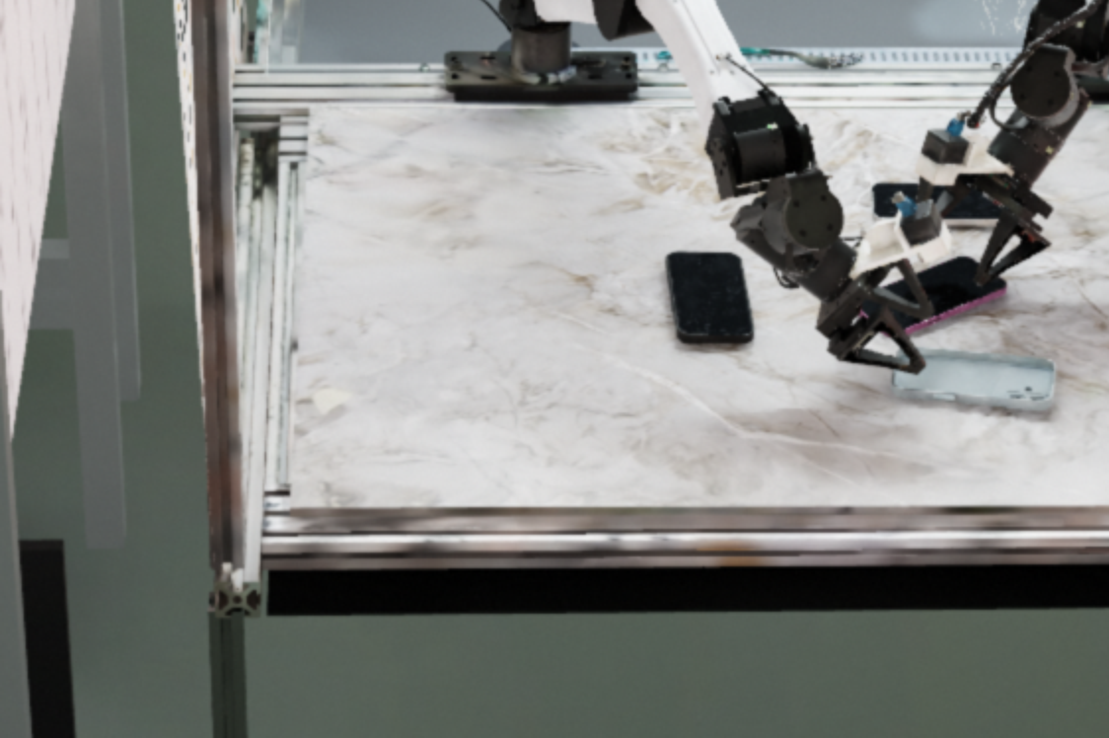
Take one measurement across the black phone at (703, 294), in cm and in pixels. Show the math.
Real span ≈ 7.2 cm
Edges: (674, 299), (745, 288)
Span in pixels = √((745 − 674)² + (299 − 288)²) = 72 px
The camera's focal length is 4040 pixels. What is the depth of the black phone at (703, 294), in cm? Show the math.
Distance from the camera = focal length × real span ÷ span in pixels = 4040 × 7.2 ÷ 72 = 404.0 cm
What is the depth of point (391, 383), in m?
3.729
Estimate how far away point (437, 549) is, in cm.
355.0
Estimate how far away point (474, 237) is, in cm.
394.6
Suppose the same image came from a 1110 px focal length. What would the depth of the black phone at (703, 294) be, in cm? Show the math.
Distance from the camera = focal length × real span ÷ span in pixels = 1110 × 7.2 ÷ 72 = 111.0 cm
